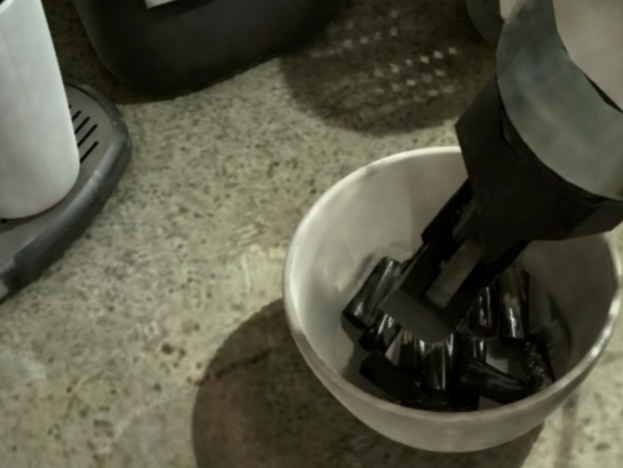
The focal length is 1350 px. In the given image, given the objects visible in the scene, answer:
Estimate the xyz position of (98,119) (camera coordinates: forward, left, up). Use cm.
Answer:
(78.4, 12.3, 6.6)

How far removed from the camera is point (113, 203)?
77.1 cm

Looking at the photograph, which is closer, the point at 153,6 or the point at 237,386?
the point at 237,386

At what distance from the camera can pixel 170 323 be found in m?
0.719

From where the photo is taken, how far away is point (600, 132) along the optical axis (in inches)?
16.38

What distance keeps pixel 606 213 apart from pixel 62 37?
47.0 cm

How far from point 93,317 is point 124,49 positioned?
0.169m

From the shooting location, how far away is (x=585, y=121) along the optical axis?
16.41 inches

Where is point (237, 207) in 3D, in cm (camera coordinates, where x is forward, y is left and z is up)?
(76.2, 4.2, 1.5)

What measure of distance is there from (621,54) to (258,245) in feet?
1.239

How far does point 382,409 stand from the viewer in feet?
1.930

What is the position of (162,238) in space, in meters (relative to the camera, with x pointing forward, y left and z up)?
(0.753, 0.083, -0.003)

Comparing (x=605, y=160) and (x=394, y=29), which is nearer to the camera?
(x=605, y=160)

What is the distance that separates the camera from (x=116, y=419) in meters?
0.687

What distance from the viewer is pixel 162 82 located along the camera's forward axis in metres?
0.806

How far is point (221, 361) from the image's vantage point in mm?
703

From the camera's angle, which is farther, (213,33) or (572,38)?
(213,33)

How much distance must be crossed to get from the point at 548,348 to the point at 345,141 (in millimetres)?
183

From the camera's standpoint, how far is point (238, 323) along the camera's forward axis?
2.349ft

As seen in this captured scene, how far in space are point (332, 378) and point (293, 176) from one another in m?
0.200

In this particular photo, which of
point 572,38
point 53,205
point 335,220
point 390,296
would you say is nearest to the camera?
point 572,38

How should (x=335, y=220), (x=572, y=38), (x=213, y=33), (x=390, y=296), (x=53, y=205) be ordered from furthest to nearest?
1. (x=213, y=33)
2. (x=53, y=205)
3. (x=335, y=220)
4. (x=390, y=296)
5. (x=572, y=38)

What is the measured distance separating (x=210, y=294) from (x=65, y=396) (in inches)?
3.69
